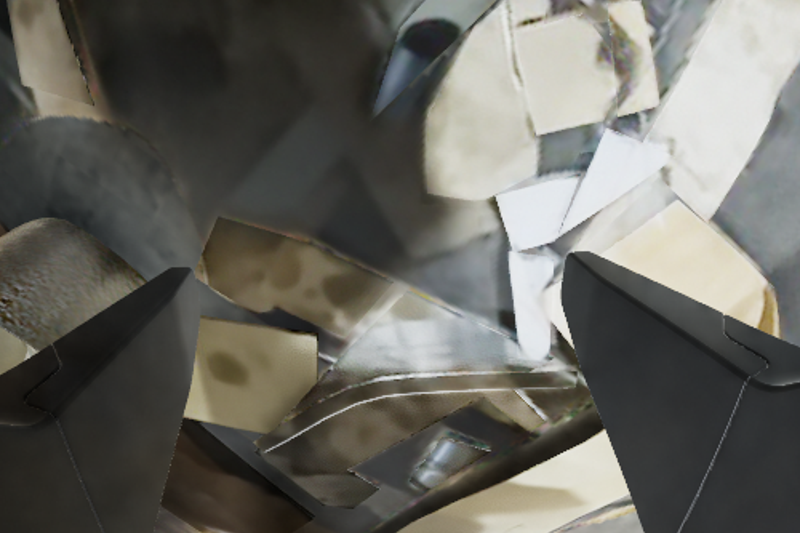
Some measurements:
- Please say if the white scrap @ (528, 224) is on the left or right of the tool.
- Confirmed: right.
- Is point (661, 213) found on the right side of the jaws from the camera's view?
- Yes.
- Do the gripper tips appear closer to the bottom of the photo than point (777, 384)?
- No.
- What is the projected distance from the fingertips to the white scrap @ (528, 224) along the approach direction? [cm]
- Around 10.7 cm forward.
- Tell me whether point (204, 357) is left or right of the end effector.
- Point (204, 357)? left.
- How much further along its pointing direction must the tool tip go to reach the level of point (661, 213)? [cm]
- 9.8 cm or so.
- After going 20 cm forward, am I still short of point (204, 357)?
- No.
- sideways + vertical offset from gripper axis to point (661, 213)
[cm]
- In the tool frame, pointing the fingers straight at point (661, 213) calls for a shift of 11.4 cm right and 2.7 cm down.
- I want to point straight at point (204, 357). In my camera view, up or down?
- That's a move down.
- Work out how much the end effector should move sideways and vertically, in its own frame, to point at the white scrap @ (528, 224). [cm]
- The gripper should go 6.5 cm right and 3.7 cm down.
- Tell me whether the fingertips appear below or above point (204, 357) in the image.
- The fingertips appear above point (204, 357) in the image.
